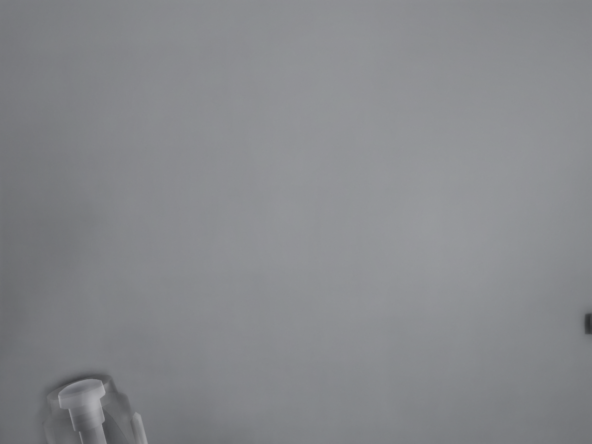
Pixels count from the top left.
1. Judging from the image, how far is point 65,391 from point 68,391 (centimetres)?
The distance is about 0.1 cm.
2. So how far is point 65,389 from point 75,390 (centimetres)?
Straight line: 0.3 cm.
3. what depth is point 72,392 at
(Unit: centimetres)
About 12.1 cm from the camera.
4. Tell me how far into the scene point 65,389 sits, measured from the camera. (Unit: centimetres)
Its depth is about 12.3 cm.
